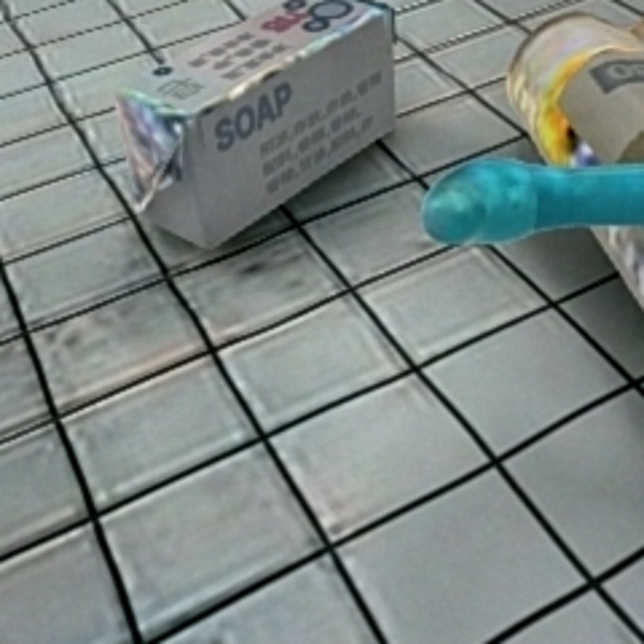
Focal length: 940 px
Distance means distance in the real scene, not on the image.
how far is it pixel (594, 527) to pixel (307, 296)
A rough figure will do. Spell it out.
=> eleven centimetres
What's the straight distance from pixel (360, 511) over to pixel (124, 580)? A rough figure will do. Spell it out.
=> six centimetres
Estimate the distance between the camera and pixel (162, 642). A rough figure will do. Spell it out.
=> twenty-one centimetres
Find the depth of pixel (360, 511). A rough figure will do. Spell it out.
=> twenty-three centimetres
